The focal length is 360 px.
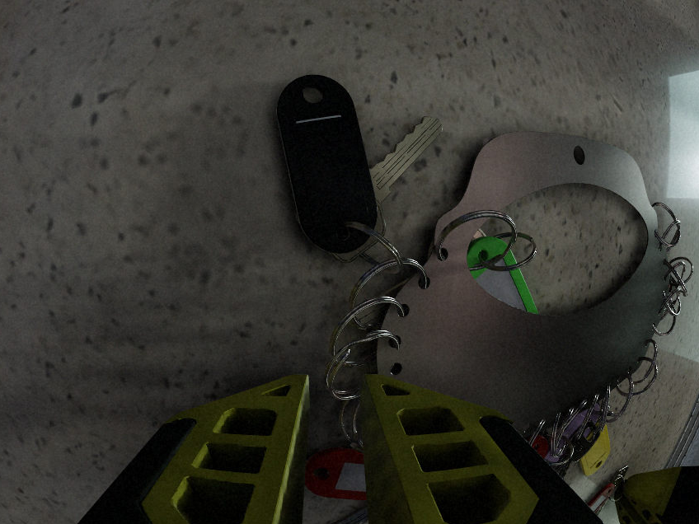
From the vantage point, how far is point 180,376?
9.6 centimetres

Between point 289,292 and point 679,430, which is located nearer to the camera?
point 289,292

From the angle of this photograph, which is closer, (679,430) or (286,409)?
(286,409)

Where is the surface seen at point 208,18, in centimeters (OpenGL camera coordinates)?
(-4.0, 7.2, -8.4)

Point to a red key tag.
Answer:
[605,493]

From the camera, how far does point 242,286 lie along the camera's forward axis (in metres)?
0.097

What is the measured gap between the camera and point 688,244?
0.535 ft

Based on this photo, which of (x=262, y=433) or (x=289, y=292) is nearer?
(x=262, y=433)

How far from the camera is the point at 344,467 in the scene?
109 mm

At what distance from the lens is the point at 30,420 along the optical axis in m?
0.082

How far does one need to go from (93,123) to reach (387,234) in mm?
93

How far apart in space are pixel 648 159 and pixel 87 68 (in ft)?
0.798

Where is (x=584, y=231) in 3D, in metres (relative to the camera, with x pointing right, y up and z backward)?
(0.098, 0.012, -0.129)

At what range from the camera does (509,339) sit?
115mm

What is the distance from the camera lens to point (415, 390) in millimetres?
77

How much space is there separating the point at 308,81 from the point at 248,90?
17 mm

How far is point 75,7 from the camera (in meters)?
0.071

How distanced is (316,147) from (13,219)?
0.315 ft

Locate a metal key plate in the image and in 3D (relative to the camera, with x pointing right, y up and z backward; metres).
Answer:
[513,369], at (0.059, -0.038, -0.118)
